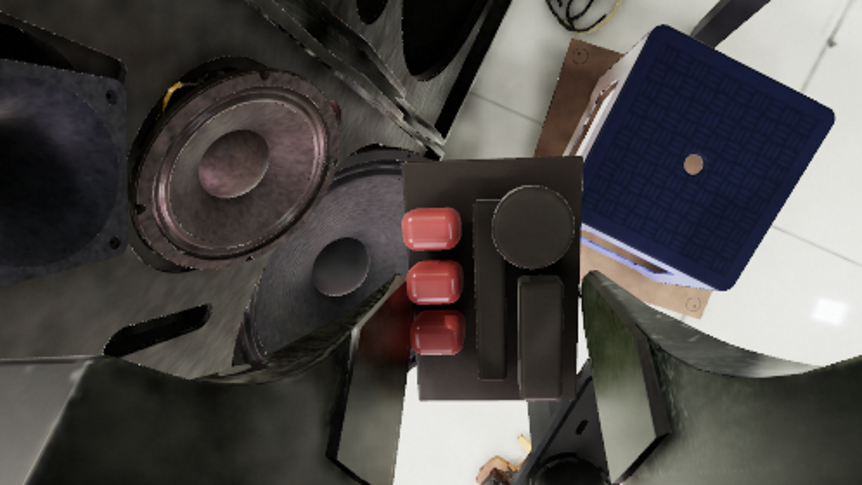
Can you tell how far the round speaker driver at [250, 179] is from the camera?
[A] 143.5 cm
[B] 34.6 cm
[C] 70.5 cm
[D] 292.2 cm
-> [B] 34.6 cm
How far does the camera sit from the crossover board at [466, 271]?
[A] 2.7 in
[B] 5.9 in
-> [B] 5.9 in
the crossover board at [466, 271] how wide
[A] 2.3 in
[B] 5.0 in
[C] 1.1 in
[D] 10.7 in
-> [A] 2.3 in
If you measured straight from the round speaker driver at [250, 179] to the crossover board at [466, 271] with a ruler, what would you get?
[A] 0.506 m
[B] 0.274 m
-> [B] 0.274 m
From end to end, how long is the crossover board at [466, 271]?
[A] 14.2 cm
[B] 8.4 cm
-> [B] 8.4 cm
